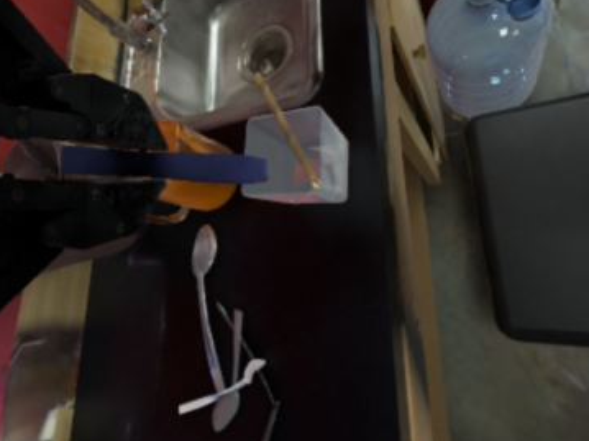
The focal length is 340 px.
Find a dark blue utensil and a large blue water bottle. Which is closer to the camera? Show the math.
Dark blue utensil: pixel (189, 163), depth ≈ 21.0 cm
Large blue water bottle: pixel (478, 50), depth ≈ 78.1 cm
Comparison: 21.0 < 78.1
Closer: dark blue utensil
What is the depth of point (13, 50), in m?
0.10
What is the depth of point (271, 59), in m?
0.67
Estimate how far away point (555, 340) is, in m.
0.75
